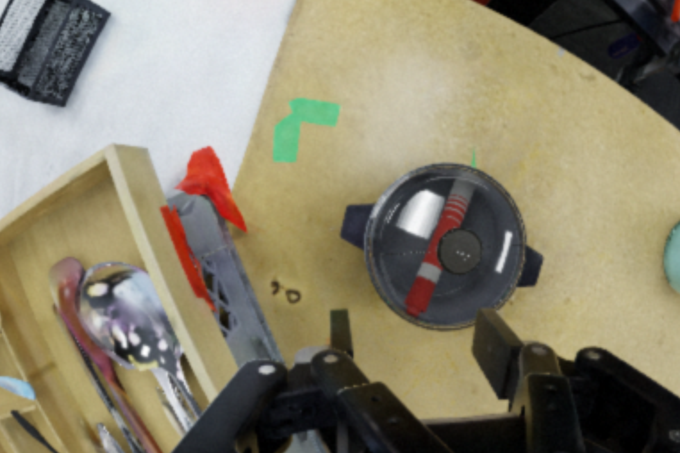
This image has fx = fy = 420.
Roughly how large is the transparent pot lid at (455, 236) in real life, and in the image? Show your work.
Real size ≈ 12.0 cm
Endpoints: (387, 305), (504, 188)
Size in the image = √((504 - 387)² + (305 - 188)²) = 165 px
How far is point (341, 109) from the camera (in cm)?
34.0
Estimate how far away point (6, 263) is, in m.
0.248
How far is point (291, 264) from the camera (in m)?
0.371
